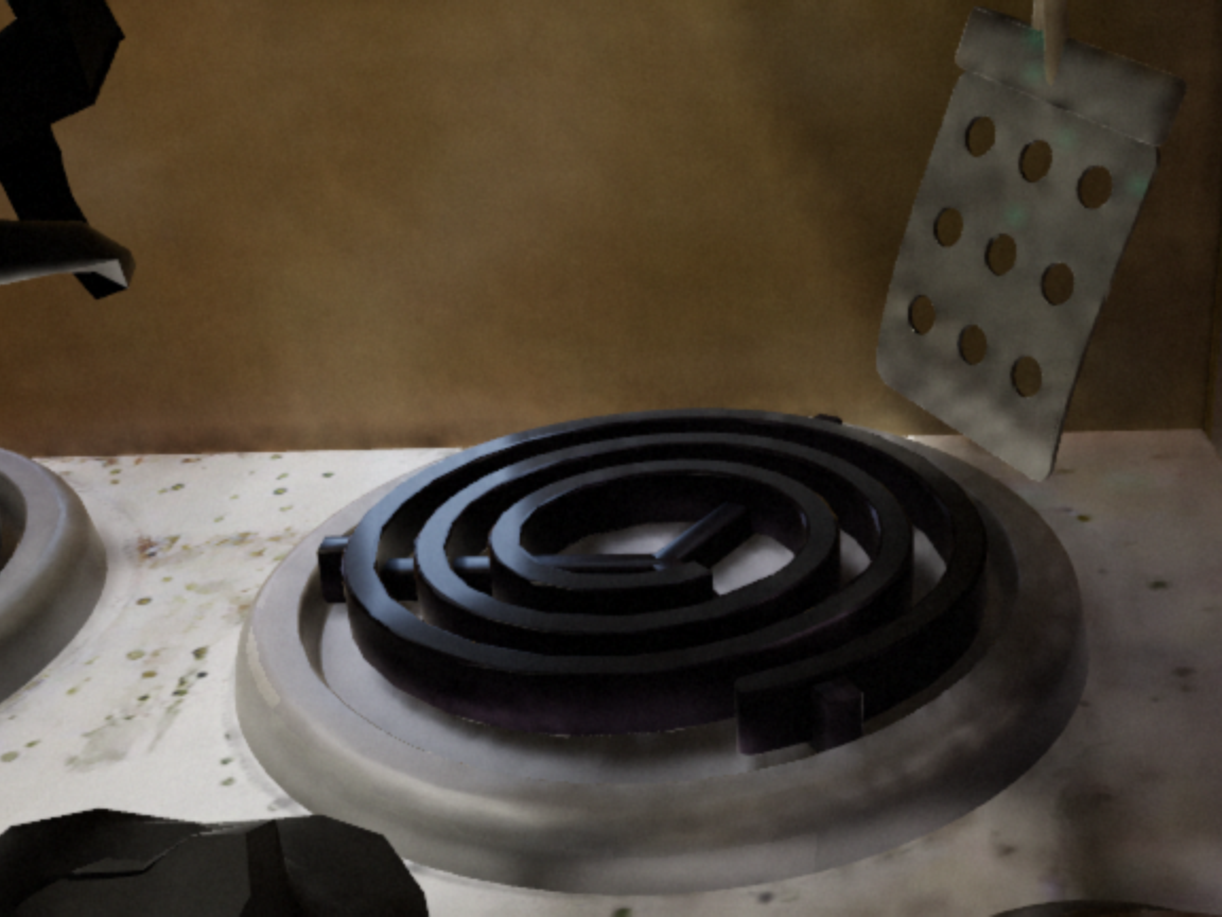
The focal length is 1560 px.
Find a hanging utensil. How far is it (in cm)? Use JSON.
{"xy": [1095, 100], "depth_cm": 14.7}
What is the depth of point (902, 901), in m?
0.191
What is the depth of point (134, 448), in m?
0.332
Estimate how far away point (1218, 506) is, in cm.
28.8
